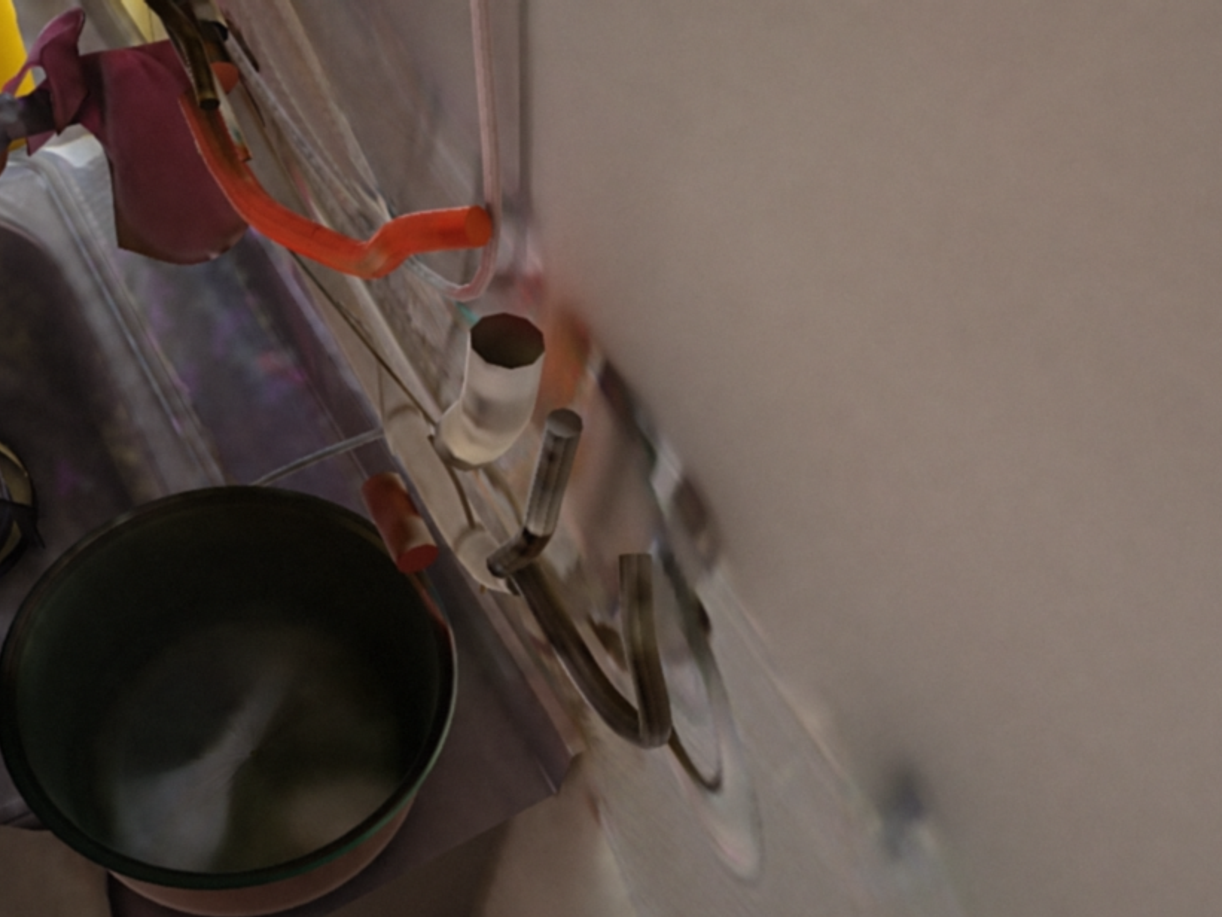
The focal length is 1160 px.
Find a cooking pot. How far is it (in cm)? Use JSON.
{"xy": [231, 718], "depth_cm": 73.3}
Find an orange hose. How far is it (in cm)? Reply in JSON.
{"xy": [398, 241], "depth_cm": 50.8}
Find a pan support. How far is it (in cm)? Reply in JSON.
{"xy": [29, 533], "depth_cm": 96.8}
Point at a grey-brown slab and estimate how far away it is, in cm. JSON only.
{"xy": [17, 874], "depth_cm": 65.6}
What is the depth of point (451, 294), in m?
0.554
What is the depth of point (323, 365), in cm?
83.6
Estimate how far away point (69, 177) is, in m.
0.946
